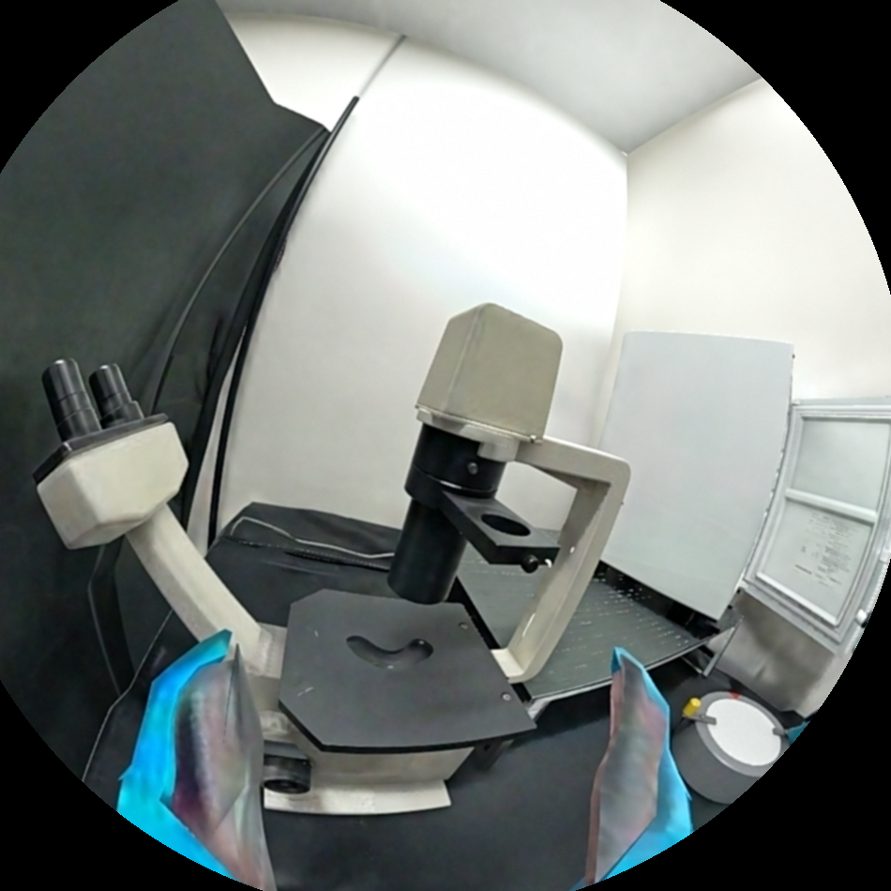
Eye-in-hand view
Figure out the distance from the fingertips to pixel x=562, y=683. I need it in centimetres.
28
Would the tool's pointing direction hit within 5 centimetres of the beige microscope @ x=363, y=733? True or false?
False
How far does the hand need to go straight ahead to be even with the beige microscope, in centimetres?
4
how far is pixel x=450, y=471 away from the gripper tips
I need it in centimetres.
11
Pixel x=112, y=423: lateral and vertical shift needed to align the TCP, in centimetres? Use signs: + is right and up.
[-22, 7]
Give the along-axis distance from the fingertip plane to pixel x=112, y=423. I need it in centimetres.
8
